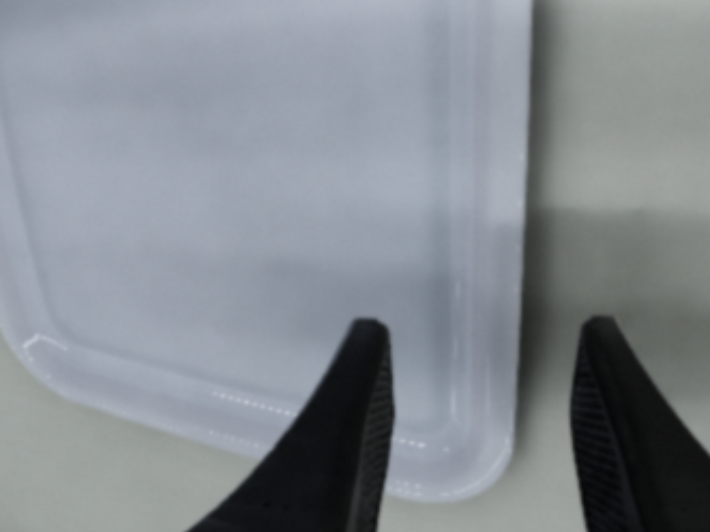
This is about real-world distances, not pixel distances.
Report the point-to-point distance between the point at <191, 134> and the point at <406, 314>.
7.6 cm
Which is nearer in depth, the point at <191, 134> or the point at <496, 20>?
the point at <496, 20>
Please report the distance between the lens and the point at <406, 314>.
22.8 cm
